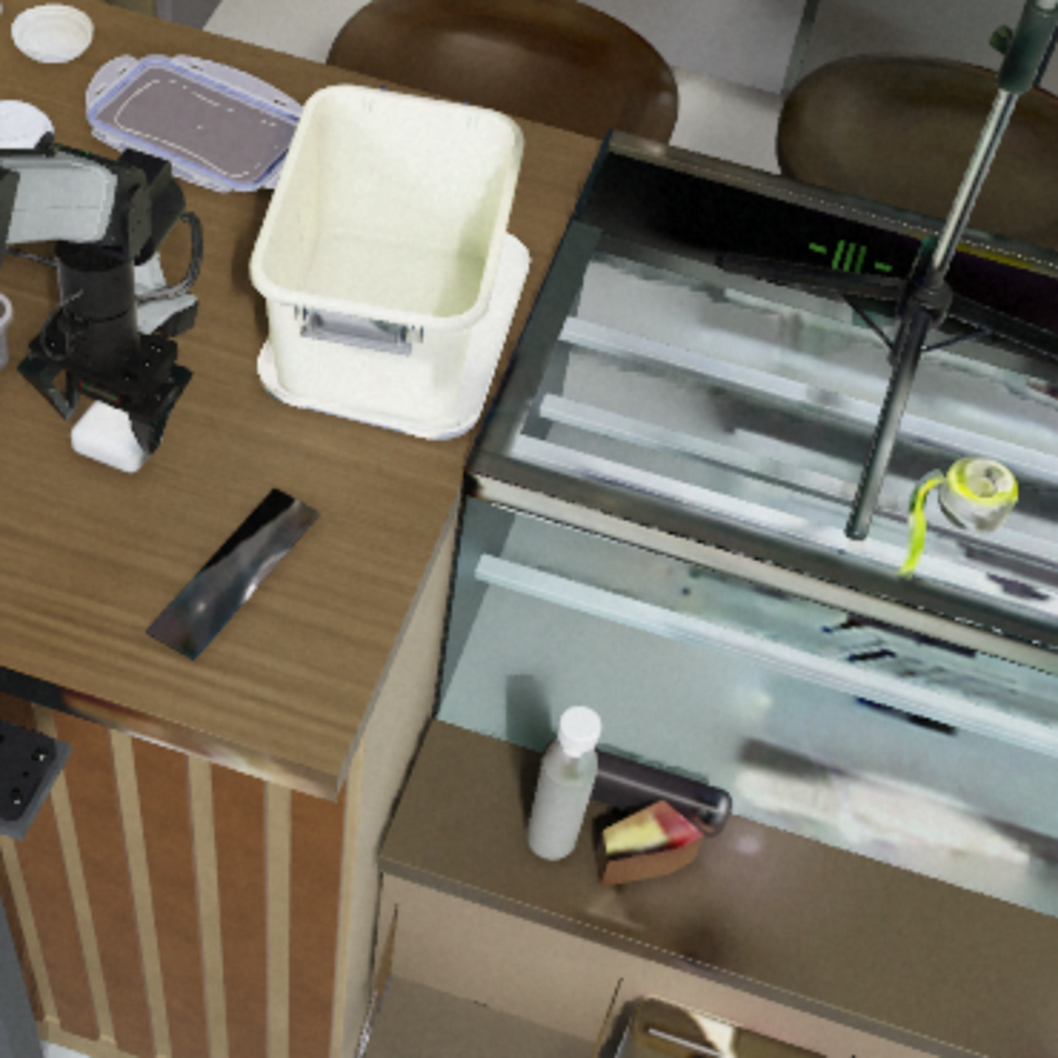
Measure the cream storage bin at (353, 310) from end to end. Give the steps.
Real span ~ 29.2 cm
Edge pixels: (342, 405), (411, 94)
Span in pixels = sqrt((411 - 342)**2 + (405 - 94)**2) = 319 px
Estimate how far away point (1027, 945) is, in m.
1.69
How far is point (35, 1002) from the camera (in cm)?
213.7
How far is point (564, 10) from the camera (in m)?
2.42
